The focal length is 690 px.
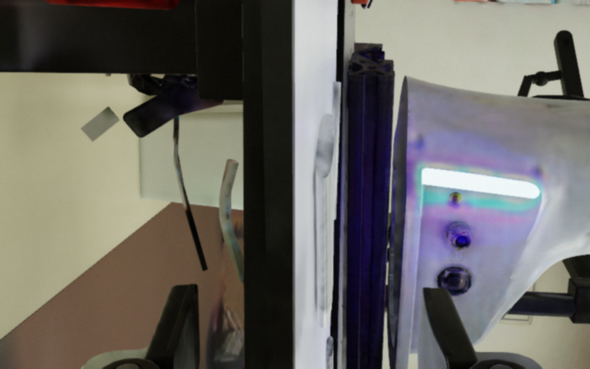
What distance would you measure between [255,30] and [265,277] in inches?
3.11

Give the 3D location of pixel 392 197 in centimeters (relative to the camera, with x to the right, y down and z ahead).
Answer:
(8.3, 1.1, 58.8)

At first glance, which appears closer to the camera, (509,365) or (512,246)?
(509,365)

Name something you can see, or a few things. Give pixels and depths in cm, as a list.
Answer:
- flat white board [311,189]: 18.5 cm

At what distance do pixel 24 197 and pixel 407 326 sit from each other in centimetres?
133.2

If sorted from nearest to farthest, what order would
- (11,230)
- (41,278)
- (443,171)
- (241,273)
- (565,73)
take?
(443,171), (241,273), (565,73), (11,230), (41,278)

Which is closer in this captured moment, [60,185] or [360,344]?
[360,344]

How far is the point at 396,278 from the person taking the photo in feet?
1.798

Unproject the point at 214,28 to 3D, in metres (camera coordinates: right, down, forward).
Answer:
(-0.035, -0.068, 0.301)

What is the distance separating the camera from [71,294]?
186.8 centimetres

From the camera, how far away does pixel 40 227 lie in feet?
5.489

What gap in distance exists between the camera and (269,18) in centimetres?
12.3

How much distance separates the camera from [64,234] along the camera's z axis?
180.8cm

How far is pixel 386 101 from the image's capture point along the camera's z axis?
38.1cm

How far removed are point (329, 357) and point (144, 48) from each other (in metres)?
0.254

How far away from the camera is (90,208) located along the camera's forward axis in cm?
197.4

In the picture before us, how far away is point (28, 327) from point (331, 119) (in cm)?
159.6

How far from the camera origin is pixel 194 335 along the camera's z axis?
0.160 metres
